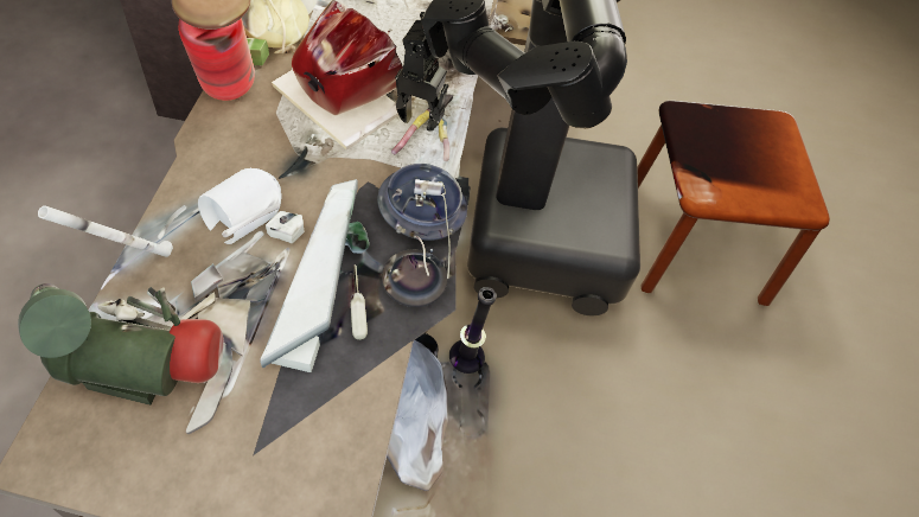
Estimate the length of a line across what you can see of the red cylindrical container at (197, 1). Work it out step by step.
True size: about 12.4 cm
Edge pixels: (180, 37), (245, 34)
Size in pixels = sqrt((245 - 180)^2 + (37 - 34)^2) = 65 px
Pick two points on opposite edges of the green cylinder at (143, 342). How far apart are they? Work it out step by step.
True size: about 29.9 cm
Edge pixels: (20, 312), (220, 362)
Size in pixels = sqrt((220 - 20)^2 + (362 - 312)^2) = 206 px
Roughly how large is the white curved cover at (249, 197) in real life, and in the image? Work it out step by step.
True size: about 15.7 cm
Edge pixels: (206, 225), (277, 181)
Size in pixels = sqrt((277 - 206)^2 + (225 - 181)^2) = 84 px
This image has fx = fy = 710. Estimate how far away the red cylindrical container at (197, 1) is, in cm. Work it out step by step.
Depth = focal length * true size / size in pixels = 710 * 12.4 / 65 = 135.4 cm
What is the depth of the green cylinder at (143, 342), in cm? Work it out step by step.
Depth = focal length * true size / size in pixels = 710 * 29.9 / 206 = 103.1 cm
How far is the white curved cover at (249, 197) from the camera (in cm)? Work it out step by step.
Depth = focal length * true size / size in pixels = 710 * 15.7 / 84 = 132.7 cm
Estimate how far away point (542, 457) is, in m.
1.795
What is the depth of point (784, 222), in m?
1.800
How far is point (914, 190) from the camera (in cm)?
238.8
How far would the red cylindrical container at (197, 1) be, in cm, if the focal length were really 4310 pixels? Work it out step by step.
Depth = focal length * true size / size in pixels = 4310 * 12.4 / 65 = 822.2 cm
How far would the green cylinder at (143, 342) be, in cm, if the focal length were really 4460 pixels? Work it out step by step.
Depth = focal length * true size / size in pixels = 4460 * 29.9 / 206 = 647.3 cm
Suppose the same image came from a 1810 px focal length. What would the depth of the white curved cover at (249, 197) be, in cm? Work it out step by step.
Depth = focal length * true size / size in pixels = 1810 * 15.7 / 84 = 338.3 cm
